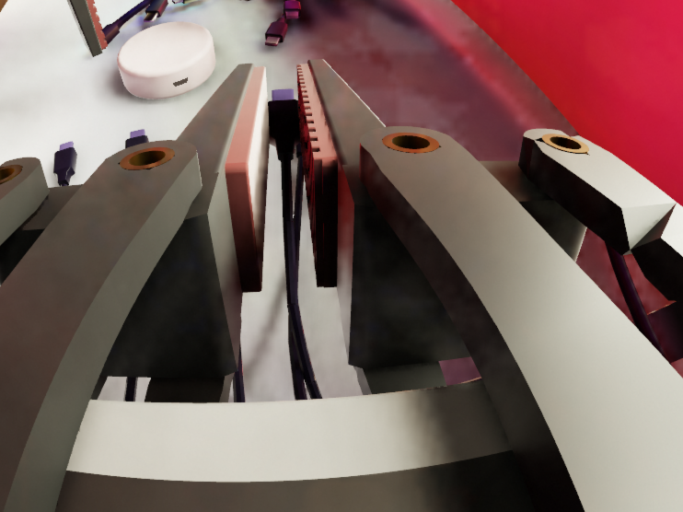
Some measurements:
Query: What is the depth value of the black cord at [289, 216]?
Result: The camera depth at the black cord at [289, 216] is 108 mm.
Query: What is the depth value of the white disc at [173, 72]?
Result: The camera depth at the white disc at [173, 72] is 175 mm.
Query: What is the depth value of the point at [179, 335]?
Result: The camera depth at the point at [179, 335] is 49 mm.
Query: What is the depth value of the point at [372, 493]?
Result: The camera depth at the point at [372, 493] is 19 mm.
